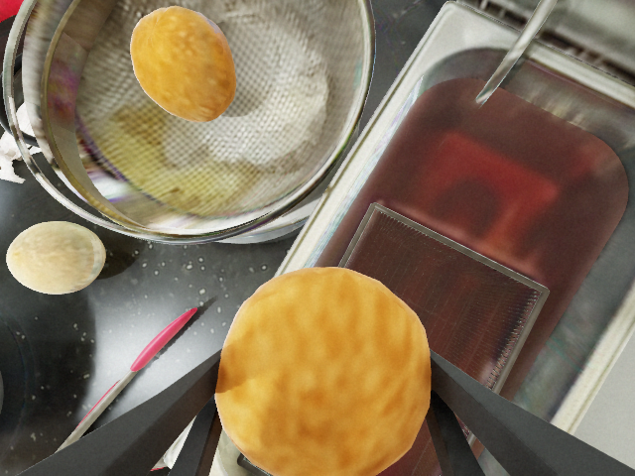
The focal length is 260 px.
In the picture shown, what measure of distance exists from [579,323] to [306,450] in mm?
175

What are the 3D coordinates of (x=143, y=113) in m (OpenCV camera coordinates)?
(-0.163, -0.117, 0.247)

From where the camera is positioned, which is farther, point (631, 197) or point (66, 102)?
point (66, 102)

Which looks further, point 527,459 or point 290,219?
point 290,219

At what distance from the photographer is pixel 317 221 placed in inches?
6.10

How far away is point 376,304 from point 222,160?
220mm

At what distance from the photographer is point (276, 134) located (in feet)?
0.786

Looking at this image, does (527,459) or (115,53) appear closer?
(527,459)

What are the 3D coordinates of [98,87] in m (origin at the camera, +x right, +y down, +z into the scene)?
(-0.192, -0.132, 0.232)

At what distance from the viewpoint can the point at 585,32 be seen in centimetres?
14.0

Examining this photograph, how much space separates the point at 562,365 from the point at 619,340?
29mm

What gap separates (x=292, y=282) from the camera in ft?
0.295

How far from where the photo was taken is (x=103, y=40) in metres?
0.227

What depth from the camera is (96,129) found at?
229mm

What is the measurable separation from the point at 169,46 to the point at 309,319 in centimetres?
20.9

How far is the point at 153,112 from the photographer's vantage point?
0.250 meters

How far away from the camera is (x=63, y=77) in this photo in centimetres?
21.2

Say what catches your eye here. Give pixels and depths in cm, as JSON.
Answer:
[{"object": "wire frying basket", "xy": [400, 218], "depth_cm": 16.4}, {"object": "golden fried ball", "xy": [329, 377], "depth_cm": 7.0}]
